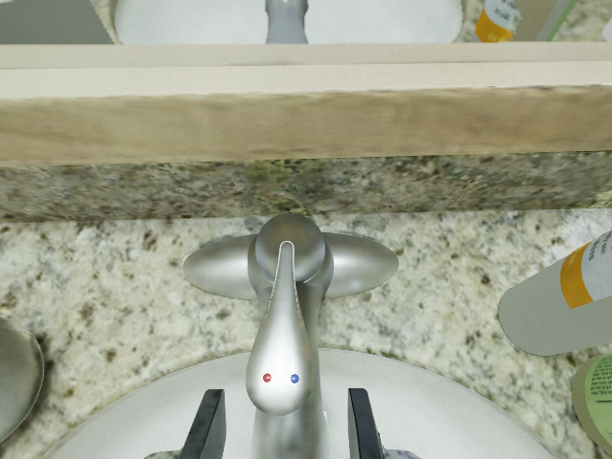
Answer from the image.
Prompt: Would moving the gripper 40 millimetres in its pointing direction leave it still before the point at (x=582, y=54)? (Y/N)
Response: Y

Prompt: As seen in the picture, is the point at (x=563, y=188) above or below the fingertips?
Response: above

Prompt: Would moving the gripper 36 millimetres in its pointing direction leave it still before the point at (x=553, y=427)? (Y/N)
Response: Y

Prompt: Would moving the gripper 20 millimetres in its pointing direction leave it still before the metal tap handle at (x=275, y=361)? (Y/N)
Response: N

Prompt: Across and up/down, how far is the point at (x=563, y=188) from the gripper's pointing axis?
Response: right by 204 millimetres, then up by 67 millimetres

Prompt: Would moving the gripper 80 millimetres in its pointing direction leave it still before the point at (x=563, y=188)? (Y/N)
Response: Y

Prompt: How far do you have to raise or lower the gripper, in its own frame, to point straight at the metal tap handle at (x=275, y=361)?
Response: up by 15 millimetres

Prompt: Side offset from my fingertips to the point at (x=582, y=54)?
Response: right by 150 millimetres

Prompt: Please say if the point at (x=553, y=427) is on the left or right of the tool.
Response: right

